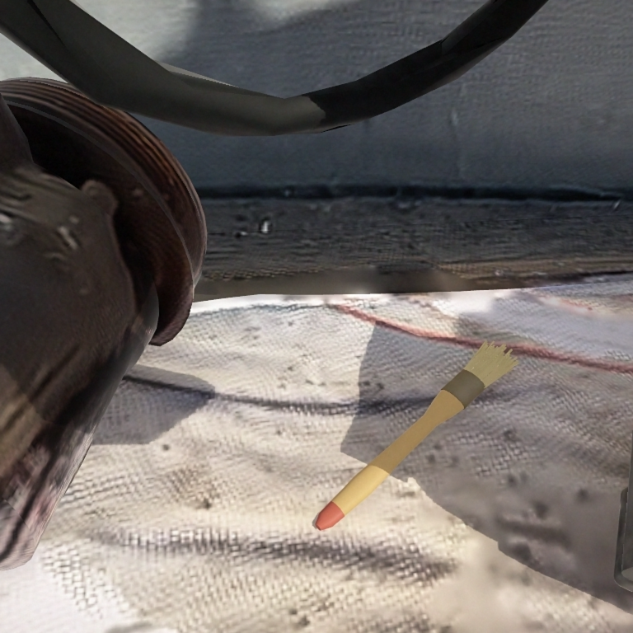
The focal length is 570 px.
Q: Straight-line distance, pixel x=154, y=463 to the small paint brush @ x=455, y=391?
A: approx. 0.132 m
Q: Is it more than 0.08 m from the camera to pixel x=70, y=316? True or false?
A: true
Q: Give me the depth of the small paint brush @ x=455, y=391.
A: approx. 0.252 m
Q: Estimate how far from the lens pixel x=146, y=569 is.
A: approx. 0.202 m
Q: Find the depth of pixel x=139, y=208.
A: approx. 0.207 m
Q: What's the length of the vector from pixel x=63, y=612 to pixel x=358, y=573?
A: approx. 0.102 m
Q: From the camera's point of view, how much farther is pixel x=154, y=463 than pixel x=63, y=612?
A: approx. 0.037 m
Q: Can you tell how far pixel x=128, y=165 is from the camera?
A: approx. 0.206 m
